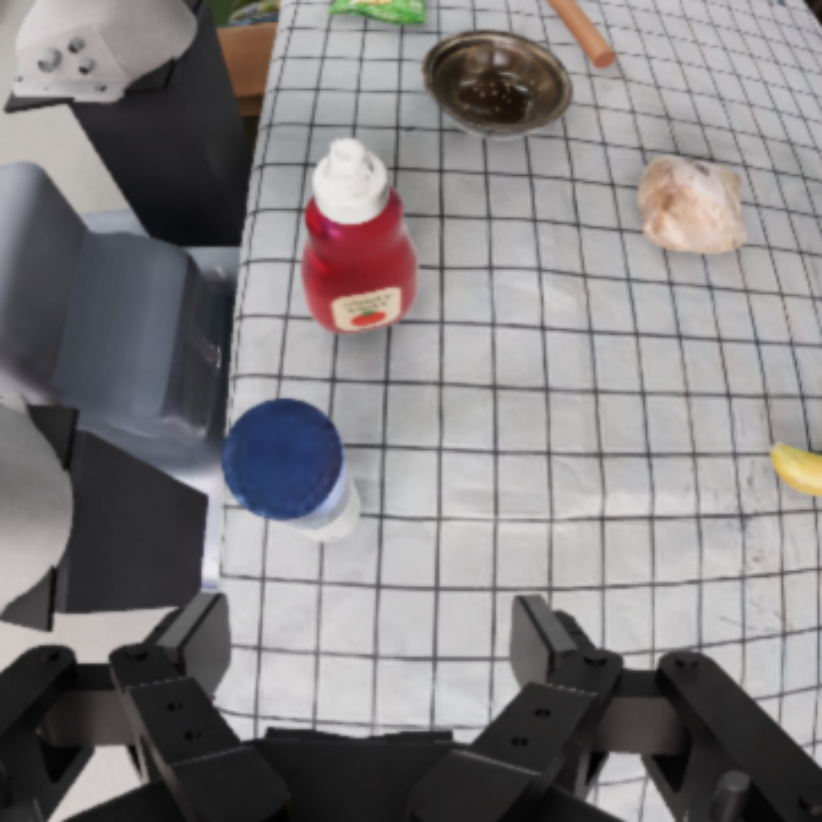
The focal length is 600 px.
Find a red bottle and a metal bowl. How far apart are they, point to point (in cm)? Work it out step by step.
Red bottle: pixel (354, 279), depth ~ 35.2 cm
Metal bowl: pixel (485, 62), depth ~ 50.8 cm
Offset across the image ~ 26.3 cm
Depth offset = 50.8 - 35.2 = 15.6 cm
Distance = sqrt(offset across the image**2 + depth offset**2) = sqrt(26.3**2 + 15.6**2) = 30.6 cm
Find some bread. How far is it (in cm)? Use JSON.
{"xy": [712, 204], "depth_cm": 43.4}
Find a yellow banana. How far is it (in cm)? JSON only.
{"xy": [795, 465], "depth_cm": 37.5}
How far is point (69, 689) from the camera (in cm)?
9.7
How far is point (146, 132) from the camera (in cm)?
60.8
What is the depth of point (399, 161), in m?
0.489
